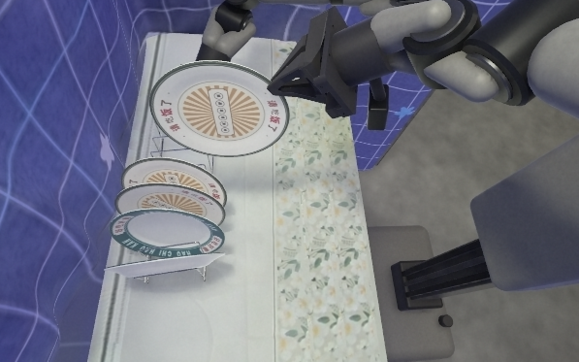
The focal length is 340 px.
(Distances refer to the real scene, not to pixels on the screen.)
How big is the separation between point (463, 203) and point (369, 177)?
0.457 metres

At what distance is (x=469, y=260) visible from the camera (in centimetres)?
80.4

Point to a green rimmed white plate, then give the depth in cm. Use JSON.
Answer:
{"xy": [183, 264], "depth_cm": 49.5}

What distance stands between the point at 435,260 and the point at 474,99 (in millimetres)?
793

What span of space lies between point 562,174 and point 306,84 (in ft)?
1.151

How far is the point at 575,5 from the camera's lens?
0.692 feet

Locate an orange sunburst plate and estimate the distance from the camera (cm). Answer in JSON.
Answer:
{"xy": [234, 114], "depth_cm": 45.7}

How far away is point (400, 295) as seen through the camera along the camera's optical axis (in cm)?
116.6

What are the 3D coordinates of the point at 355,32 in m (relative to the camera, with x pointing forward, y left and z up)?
(0.322, -0.062, 0.141)

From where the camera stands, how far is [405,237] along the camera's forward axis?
130.2 cm

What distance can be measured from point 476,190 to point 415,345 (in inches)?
33.75

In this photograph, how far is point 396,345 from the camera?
1.139 metres

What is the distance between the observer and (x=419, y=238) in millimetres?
1307

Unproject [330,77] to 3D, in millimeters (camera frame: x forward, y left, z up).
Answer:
(323, -38, 99)

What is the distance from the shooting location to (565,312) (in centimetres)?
144.9

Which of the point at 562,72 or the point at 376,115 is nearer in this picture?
the point at 562,72

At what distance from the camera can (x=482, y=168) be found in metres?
1.702

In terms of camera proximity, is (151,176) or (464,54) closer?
(464,54)
